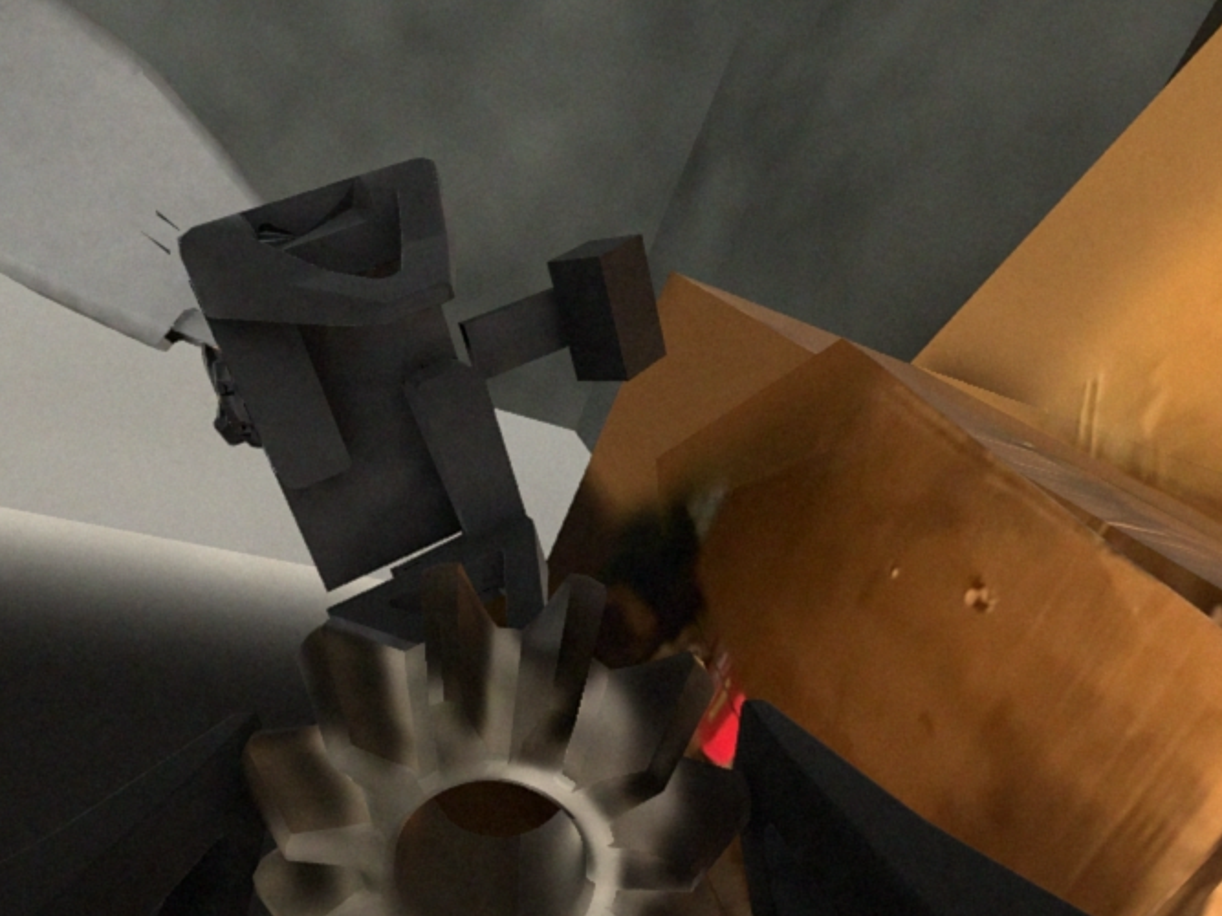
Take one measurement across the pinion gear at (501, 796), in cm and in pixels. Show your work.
Actual size ≈ 5.6 cm
Endpoints: (249, 796), (751, 796)
Size in pixels = 751 - 249 = 502 px
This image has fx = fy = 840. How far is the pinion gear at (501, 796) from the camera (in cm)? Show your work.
Distance from the camera = focal length × actual size / size in pixels = 840 × 5.6 / 502 = 9.4 cm
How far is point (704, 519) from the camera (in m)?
0.82
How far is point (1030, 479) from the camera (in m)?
0.52
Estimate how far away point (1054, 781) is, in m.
0.45
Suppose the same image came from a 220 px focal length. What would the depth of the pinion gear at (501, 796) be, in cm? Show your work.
Distance from the camera = focal length × actual size / size in pixels = 220 × 5.6 / 502 = 2.5 cm
